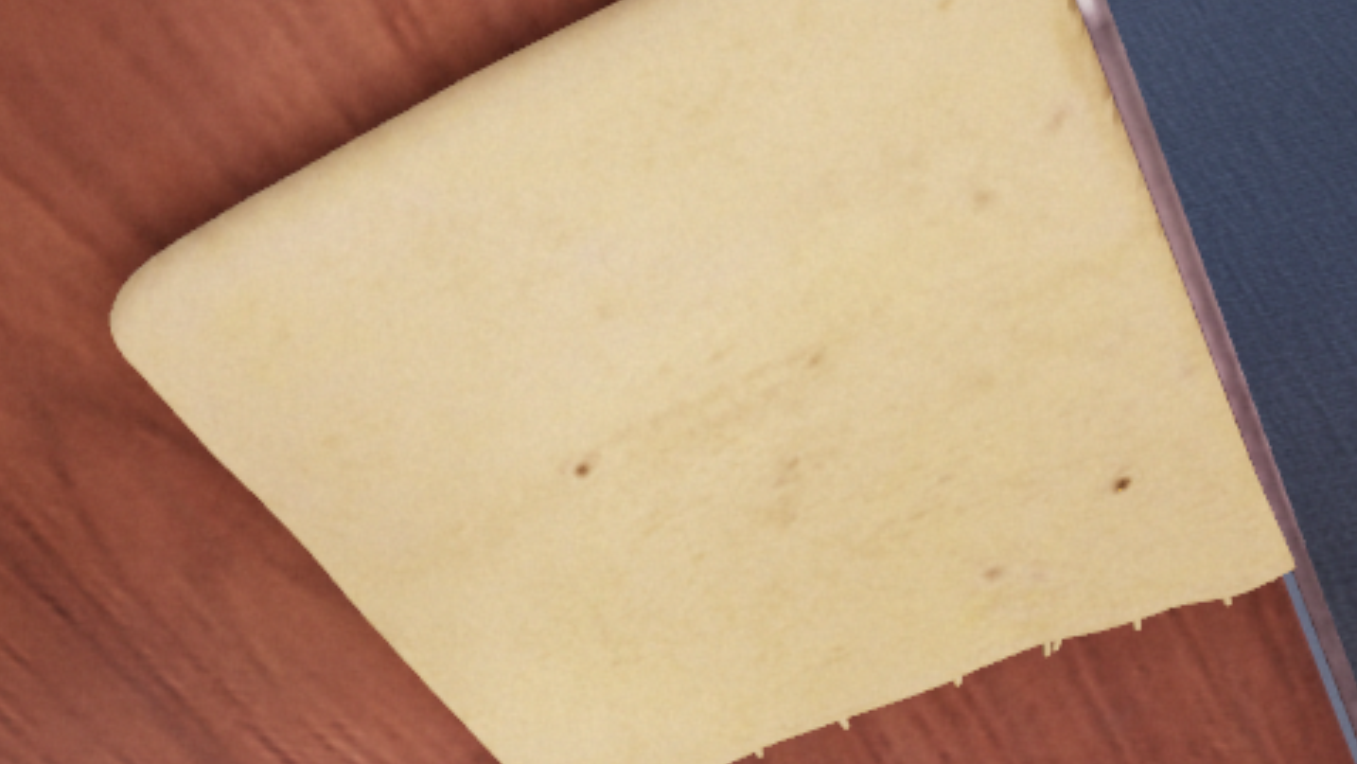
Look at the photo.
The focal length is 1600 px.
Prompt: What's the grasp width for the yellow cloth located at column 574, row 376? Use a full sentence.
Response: The breadth of the yellow cloth located at column 574, row 376 is about 10.1 centimetres.

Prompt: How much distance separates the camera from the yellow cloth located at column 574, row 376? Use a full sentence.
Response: The range from the camera to the yellow cloth located at column 574, row 376 is 17.4 centimetres.

